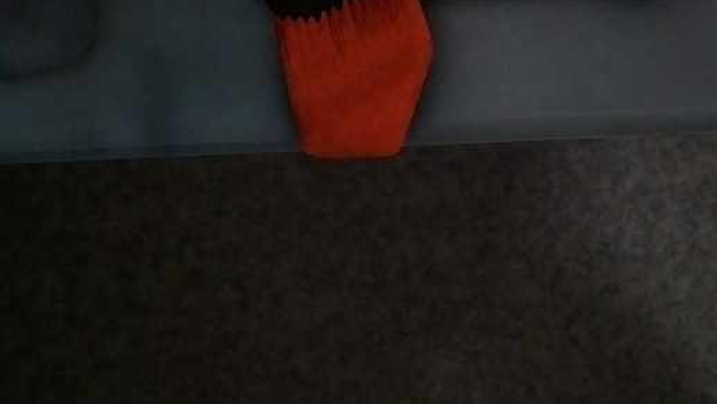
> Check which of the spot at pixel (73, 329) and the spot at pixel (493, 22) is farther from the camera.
I'd go with the spot at pixel (73, 329).
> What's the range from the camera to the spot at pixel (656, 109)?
Approximately 40.4 cm.
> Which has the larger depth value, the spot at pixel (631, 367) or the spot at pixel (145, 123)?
That would be the spot at pixel (631, 367).
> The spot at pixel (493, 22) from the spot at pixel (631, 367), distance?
57.6 cm or so.
